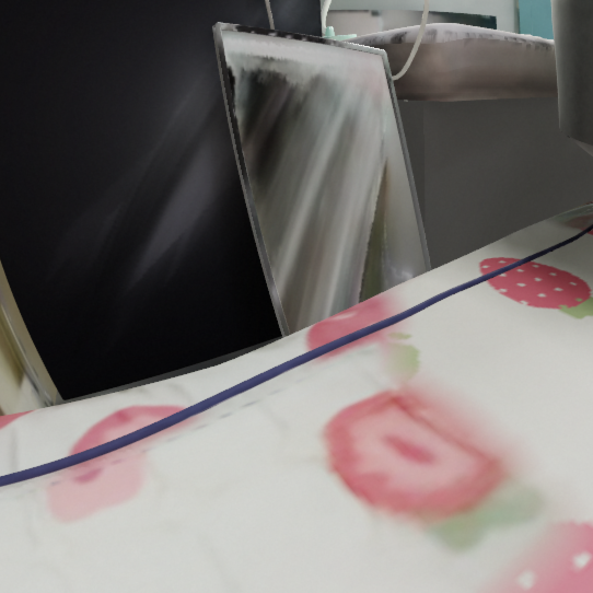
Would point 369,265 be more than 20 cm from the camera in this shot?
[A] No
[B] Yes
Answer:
[B] Yes
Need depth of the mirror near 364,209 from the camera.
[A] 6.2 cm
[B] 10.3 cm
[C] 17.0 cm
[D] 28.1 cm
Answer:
[D] 28.1 cm
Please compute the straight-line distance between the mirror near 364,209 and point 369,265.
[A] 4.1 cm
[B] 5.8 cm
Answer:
[A] 4.1 cm
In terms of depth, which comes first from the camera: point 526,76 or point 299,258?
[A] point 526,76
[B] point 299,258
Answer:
[B] point 299,258
